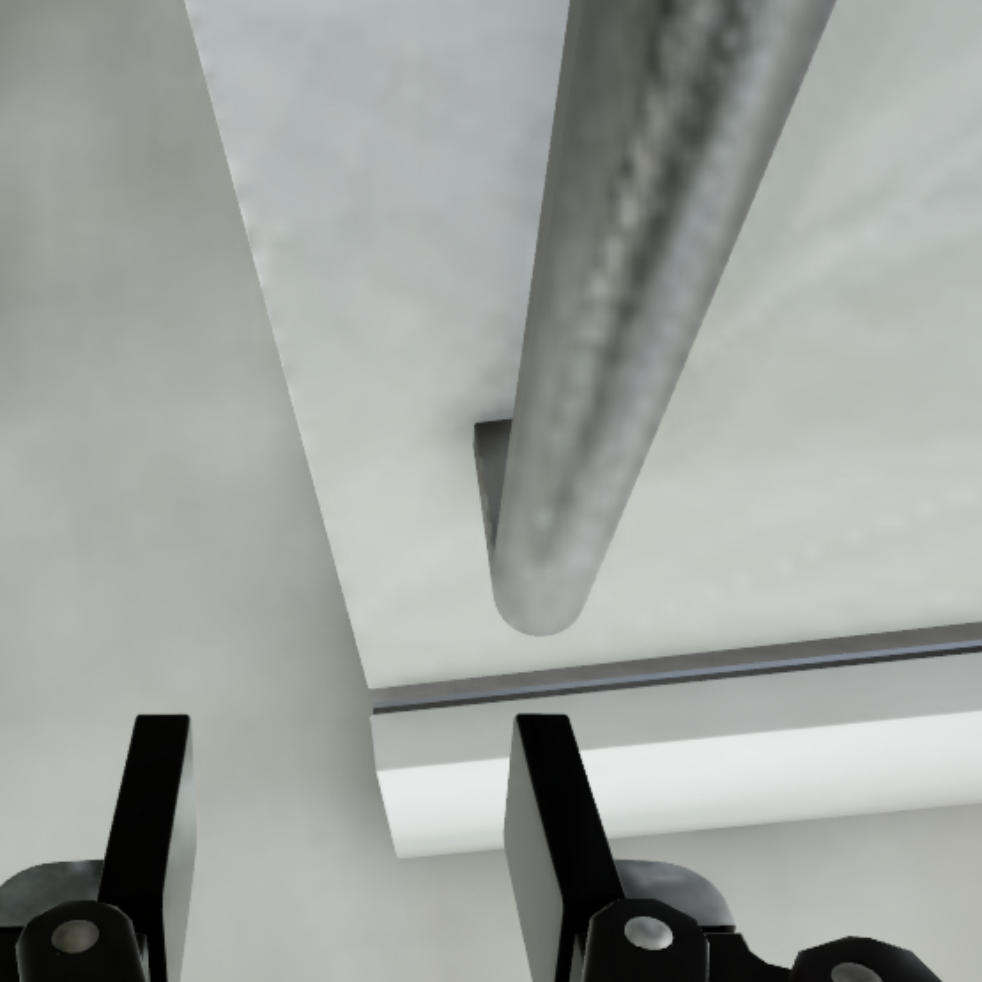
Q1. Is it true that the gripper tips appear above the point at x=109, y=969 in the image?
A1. yes

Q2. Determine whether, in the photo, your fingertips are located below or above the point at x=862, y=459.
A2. below

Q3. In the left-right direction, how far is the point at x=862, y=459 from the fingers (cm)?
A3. right 10.4 centimetres

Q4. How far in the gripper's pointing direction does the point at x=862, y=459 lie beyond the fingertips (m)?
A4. 0.098 metres

